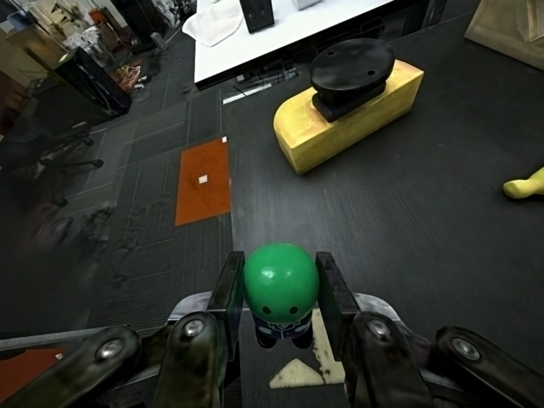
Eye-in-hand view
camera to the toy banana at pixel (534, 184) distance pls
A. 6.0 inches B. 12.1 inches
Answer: A
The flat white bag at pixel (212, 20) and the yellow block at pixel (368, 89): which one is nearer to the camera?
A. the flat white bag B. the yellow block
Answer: B
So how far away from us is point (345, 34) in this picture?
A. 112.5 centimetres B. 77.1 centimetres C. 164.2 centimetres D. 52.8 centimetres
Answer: D
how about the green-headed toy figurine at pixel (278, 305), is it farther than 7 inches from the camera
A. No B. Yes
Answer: A
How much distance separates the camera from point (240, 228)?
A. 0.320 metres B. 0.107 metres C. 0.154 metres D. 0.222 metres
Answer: D
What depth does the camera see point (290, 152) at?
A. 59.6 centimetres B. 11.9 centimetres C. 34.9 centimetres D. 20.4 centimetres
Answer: D
